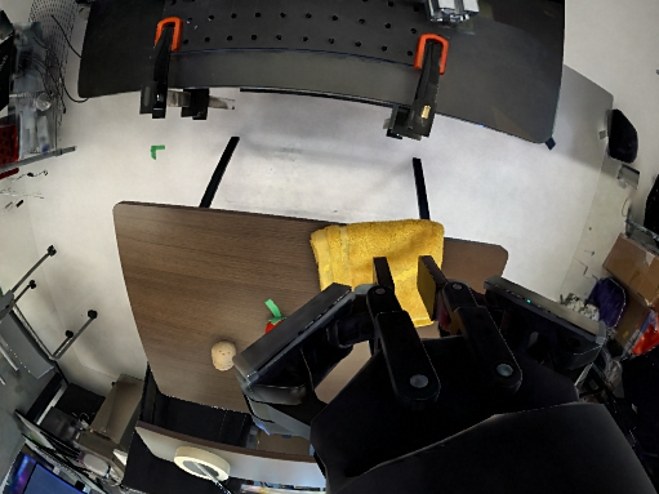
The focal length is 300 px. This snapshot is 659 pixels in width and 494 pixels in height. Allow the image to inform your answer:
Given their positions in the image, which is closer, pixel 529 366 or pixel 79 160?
pixel 529 366

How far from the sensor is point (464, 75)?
0.24m

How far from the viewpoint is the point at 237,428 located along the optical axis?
1208 mm

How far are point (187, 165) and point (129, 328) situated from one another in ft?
3.45

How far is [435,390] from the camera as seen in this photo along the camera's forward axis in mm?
66

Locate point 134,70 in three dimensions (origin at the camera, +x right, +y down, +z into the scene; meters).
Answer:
(-0.226, -0.200, 0.244)

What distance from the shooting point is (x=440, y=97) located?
25.7 centimetres

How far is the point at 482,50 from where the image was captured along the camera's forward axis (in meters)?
0.23

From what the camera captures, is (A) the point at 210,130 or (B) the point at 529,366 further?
(A) the point at 210,130

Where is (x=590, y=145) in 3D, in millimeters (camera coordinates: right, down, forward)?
(1205, -486, 934)

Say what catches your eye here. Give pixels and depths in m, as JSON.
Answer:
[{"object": "beige potato", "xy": [222, 348], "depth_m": 0.448}, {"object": "side chair", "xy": [45, 361], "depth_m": 0.941}]

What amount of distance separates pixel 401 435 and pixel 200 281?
0.42 m

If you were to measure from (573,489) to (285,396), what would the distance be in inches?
2.89

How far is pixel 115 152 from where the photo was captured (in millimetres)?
1011

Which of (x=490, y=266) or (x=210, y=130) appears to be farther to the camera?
(x=210, y=130)

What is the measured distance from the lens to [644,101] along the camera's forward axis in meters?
0.78

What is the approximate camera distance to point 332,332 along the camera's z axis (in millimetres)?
120

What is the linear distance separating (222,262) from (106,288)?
1407 millimetres
